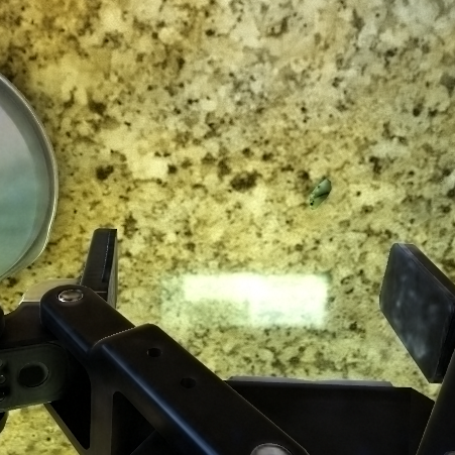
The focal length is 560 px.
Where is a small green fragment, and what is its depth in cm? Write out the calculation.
Position in the image: (314, 200)
Edges: (309, 204), (330, 183)
Apparent size = √((330 − 309)² + (204 − 183)²) = 30 px
Physical size ≈ 1.7 cm
Distance from the camera = focal length × physical size ÷ apparent size = 560 × 1.7 ÷ 30 = 31.7 cm
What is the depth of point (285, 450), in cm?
7.2
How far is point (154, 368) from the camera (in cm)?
8.6
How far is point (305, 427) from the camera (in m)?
0.086
